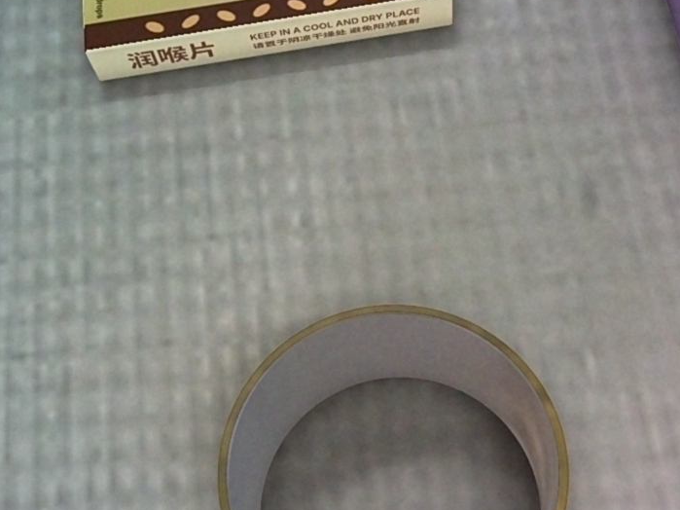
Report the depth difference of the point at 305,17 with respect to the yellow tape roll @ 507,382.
78 mm.
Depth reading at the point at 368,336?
298 mm.
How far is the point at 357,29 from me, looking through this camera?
378 mm.
